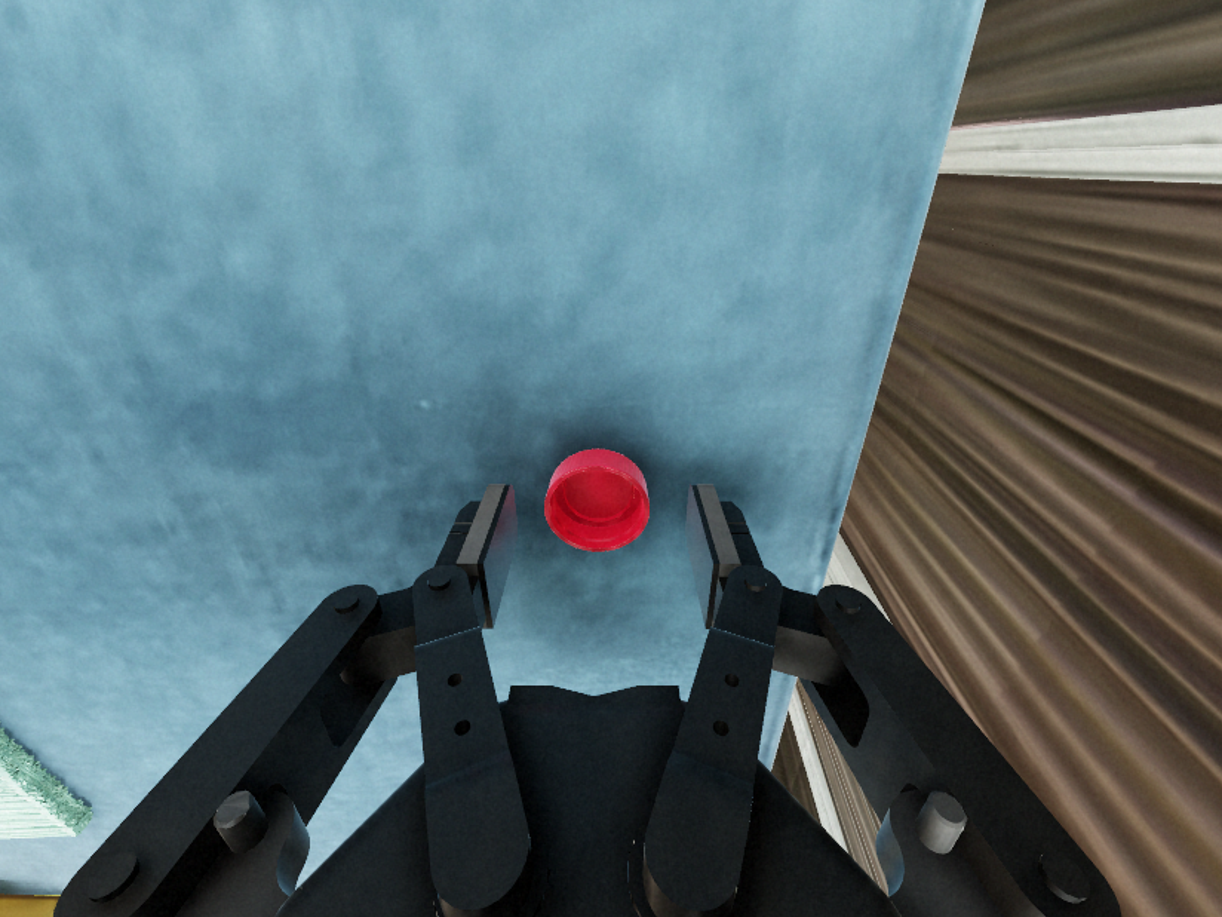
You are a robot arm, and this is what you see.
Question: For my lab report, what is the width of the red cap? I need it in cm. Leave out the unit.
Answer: 3.2

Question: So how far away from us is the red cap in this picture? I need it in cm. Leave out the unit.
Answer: 16.6

